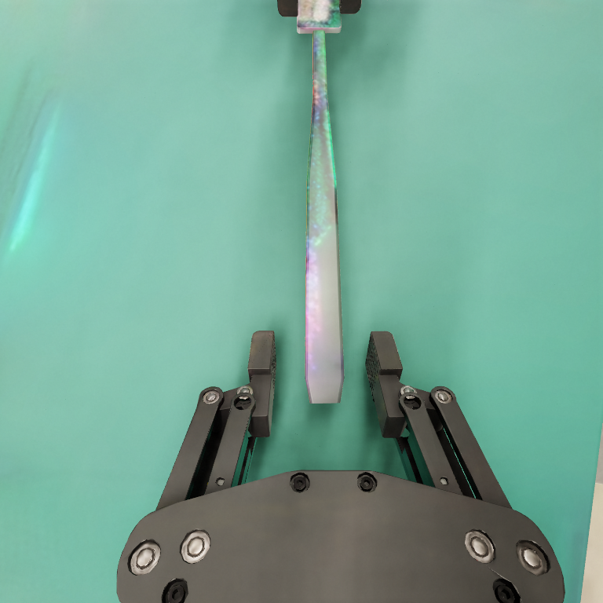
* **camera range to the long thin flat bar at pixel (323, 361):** 11.7 cm.
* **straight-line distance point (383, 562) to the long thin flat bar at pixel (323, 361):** 5.7 cm.
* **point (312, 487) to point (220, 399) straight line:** 3.9 cm.
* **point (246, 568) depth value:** 7.1 cm.
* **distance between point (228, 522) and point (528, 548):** 6.5 cm.
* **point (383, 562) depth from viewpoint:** 7.2 cm.
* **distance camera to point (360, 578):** 7.0 cm.
